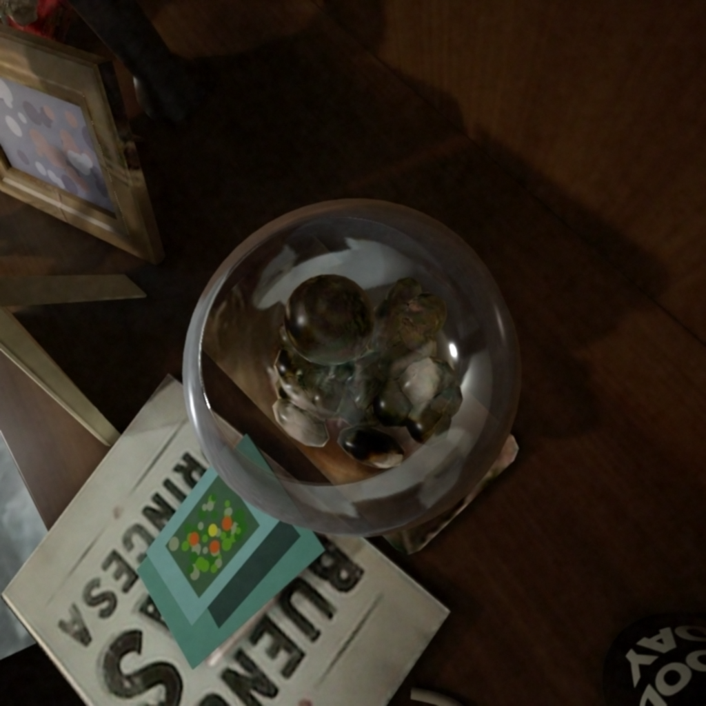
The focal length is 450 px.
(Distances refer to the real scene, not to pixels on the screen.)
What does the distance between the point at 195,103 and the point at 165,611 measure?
15.07 inches

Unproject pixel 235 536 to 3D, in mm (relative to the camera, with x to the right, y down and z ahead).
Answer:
(-72, 113, 280)

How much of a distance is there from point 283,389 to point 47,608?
0.23 m

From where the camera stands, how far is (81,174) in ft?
1.09

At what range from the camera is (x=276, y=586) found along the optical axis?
0.27 metres

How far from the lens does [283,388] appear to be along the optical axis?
0.890 feet

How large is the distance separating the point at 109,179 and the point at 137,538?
0.24 metres

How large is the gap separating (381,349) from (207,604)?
186mm

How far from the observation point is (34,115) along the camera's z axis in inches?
12.40

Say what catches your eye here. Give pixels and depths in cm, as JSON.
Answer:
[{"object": "teal card", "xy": [190, 585], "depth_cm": 27.9}, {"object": "dark glossy ball", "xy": [331, 303], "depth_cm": 23.4}]

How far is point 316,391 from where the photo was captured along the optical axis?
26.4 centimetres

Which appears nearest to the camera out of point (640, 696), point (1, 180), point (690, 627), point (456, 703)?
point (640, 696)

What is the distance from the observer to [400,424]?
0.26 meters

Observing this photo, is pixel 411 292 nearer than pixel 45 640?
Yes

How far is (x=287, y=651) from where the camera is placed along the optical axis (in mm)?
271

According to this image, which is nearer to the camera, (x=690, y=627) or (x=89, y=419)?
(x=690, y=627)

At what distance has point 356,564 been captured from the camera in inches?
10.76

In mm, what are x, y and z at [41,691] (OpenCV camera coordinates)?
(-393, 426, 573)
